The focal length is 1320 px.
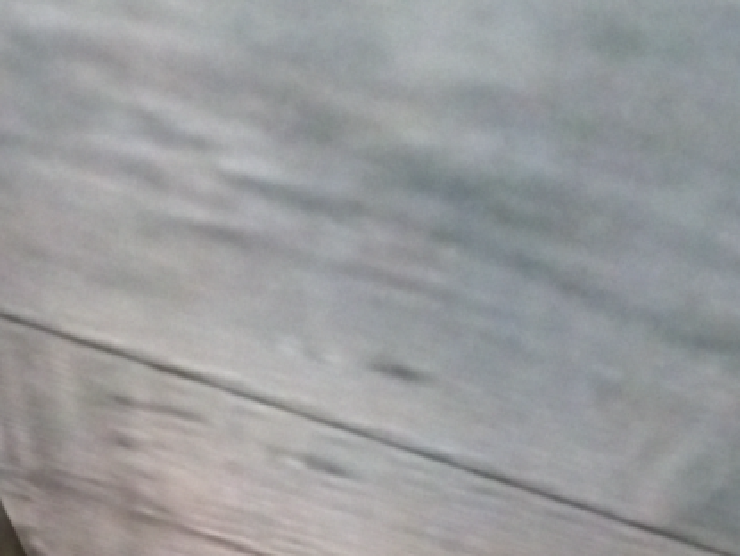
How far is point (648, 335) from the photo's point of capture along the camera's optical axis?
110 mm

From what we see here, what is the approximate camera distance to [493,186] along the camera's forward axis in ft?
0.326

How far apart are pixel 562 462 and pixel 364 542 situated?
0.046m

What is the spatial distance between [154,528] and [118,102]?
0.341 feet

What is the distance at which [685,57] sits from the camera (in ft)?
0.271

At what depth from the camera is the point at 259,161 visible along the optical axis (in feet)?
0.349

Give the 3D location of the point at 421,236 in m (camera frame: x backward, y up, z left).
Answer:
(-0.108, 0.003, -0.004)

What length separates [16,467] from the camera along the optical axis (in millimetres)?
192

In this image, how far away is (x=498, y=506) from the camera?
5.84 inches

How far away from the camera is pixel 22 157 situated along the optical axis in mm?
118

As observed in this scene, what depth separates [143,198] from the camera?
0.383 feet

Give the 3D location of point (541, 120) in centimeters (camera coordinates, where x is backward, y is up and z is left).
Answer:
(-9.2, 1.1, -1.2)

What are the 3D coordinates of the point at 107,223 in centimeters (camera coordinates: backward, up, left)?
(-12.3, 0.5, 2.4)

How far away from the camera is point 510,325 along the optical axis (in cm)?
11.5
